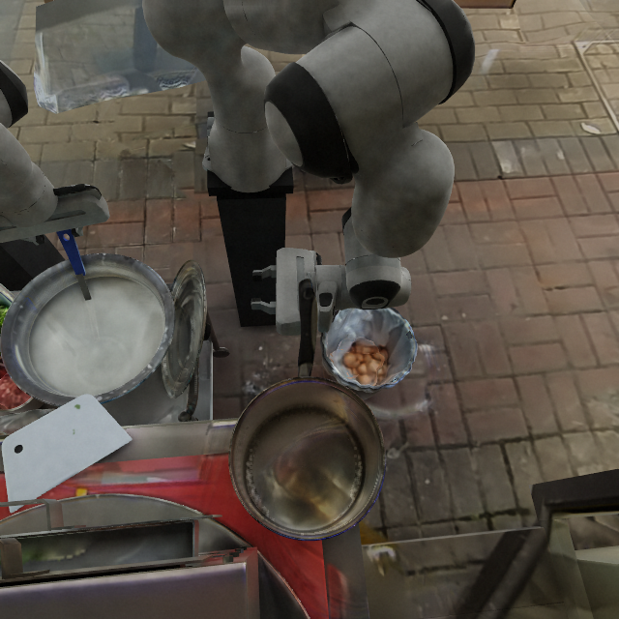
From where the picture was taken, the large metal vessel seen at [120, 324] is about 91.2 centimetres away.
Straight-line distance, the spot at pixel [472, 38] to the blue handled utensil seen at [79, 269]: 77.4 centimetres.
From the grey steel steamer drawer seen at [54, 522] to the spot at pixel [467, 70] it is 53.9 centimetres.
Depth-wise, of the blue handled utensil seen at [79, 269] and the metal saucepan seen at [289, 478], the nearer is the metal saucepan.
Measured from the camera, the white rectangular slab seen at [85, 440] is 59.3 centimetres away.
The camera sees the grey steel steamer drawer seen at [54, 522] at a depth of 36.6 centimetres.
